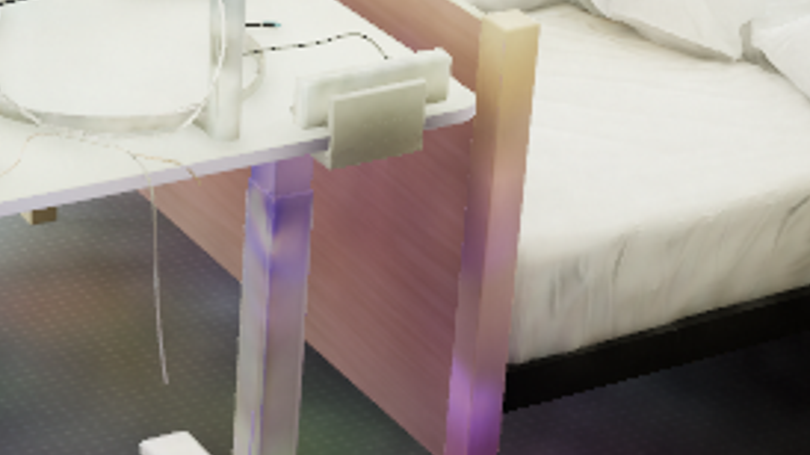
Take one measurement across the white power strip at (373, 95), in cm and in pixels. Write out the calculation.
True size ~ 13.2 cm
Edge pixels: (366, 62), (386, 158)
Size in the image = sqrt((386 - 366)**2 + (158 - 62)**2) = 98 px
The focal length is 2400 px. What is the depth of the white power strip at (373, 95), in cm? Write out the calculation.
Depth = focal length * true size / size in the image = 2400 * 13.2 / 98 = 323.3 cm
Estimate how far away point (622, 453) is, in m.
4.188
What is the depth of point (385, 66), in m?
3.079
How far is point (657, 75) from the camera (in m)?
3.994
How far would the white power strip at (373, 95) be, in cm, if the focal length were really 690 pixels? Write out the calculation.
Depth = focal length * true size / size in the image = 690 * 13.2 / 98 = 92.9 cm
